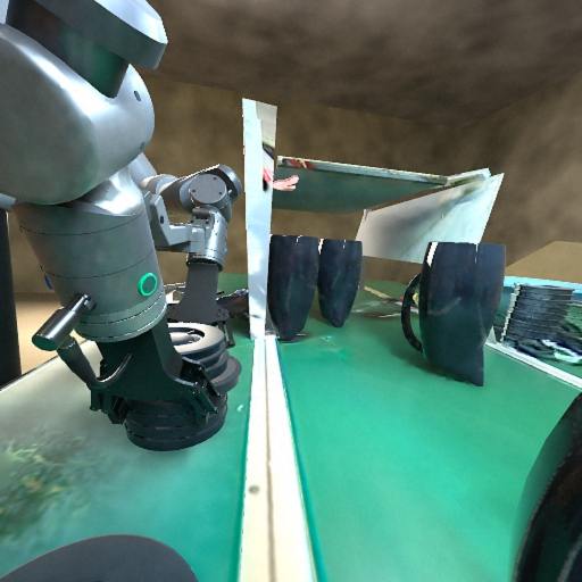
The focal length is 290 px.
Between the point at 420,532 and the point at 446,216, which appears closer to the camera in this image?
the point at 420,532

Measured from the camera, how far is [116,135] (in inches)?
4.76

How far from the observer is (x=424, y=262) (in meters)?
0.52

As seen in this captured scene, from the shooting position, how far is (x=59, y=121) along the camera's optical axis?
10.0 centimetres

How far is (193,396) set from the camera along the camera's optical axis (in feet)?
0.82

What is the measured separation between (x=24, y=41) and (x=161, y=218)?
12.0cm

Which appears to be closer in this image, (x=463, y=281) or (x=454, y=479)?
(x=454, y=479)

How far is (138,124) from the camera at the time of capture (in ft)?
0.46

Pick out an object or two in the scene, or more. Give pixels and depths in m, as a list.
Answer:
- panel (393, 233): 1.065 m
- dark jug (471, 315): 0.460 m

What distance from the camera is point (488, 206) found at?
63.0 cm

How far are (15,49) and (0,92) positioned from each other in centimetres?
1.5

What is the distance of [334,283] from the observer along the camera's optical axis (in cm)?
76.9

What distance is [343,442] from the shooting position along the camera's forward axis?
32.6cm

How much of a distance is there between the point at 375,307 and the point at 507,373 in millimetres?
553

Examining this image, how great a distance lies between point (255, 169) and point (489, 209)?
49.7cm

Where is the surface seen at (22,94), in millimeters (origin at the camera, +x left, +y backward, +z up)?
(87, -95, 63)

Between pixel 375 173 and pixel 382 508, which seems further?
pixel 375 173

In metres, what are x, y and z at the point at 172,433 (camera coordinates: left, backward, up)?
(0.119, -0.295, -0.143)
